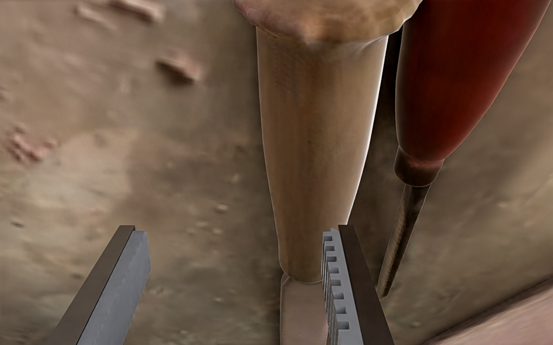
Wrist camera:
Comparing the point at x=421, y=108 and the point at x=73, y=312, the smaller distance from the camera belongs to the point at x=73, y=312.
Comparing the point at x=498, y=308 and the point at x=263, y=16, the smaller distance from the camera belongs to the point at x=263, y=16.
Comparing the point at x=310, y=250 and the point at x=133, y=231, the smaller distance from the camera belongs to the point at x=133, y=231.
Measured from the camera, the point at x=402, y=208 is 0.179 meters away.
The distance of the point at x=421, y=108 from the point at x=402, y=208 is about 0.058 meters.
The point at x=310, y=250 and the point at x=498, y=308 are 0.124 meters apart.
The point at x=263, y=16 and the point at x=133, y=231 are 0.057 meters apart.
